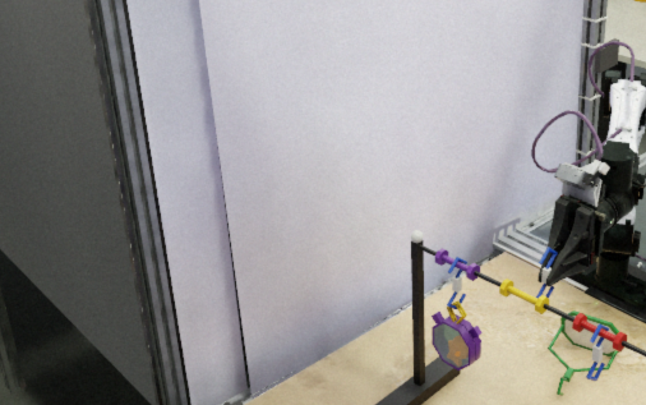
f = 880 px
[INFO] which nearer the spot at pixel [332, 328] or the purple octagonal ornament at [453, 344]: purple octagonal ornament at [453, 344]
[INFO] the purple octagonal ornament at [453, 344] / the spot at pixel [304, 353] distance (cm): 36
[INFO] distance from camera to the spot at pixel [304, 353] (cm): 164
[INFO] camera depth of the spot at pixel [304, 96] (cm): 144
[INFO] depth reading for the spot at pixel [63, 19] (cm): 135
[INFO] farther object (the spot at pixel [8, 327] | the spot at pixel [49, 170]): spot at pixel [8, 327]
[INFO] Euclidean distance the spot at pixel [49, 170] to the spot at pixel [83, 295] (cm): 25
[INFO] dist the spot at pixel [63, 19] to the spot at pixel [8, 327] (cm): 160
